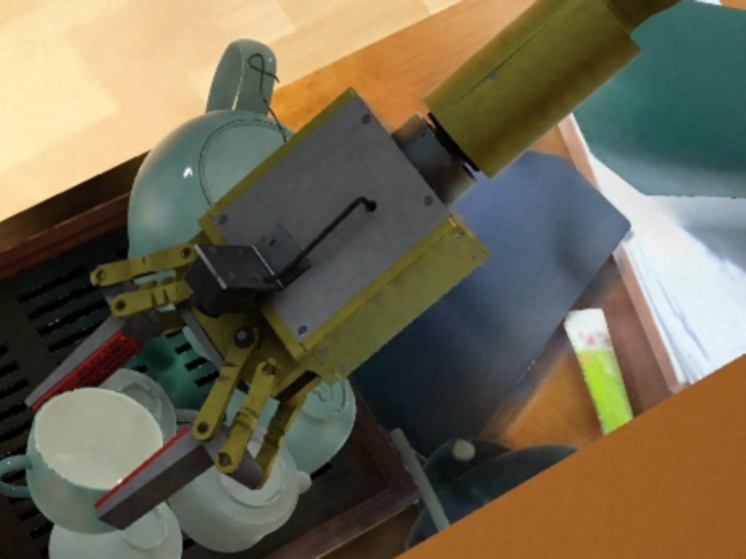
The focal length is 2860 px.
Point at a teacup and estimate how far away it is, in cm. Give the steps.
Pixel: (88, 425)
Endpoints: (45, 515), (115, 390)
Size in pixels = √((115 - 45)² + (515 - 390)²) = 143 px
Real size ≈ 6.8 cm
Distance = focal length × real size / size in pixels = 2860 × 6.8 / 143 = 136.0 cm
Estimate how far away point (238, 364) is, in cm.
127.3
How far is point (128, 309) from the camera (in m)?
1.31
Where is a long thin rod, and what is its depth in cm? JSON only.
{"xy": [423, 487], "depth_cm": 154.4}
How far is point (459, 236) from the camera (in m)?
1.25
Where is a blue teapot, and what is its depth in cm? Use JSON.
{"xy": [168, 197], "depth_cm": 145.1}
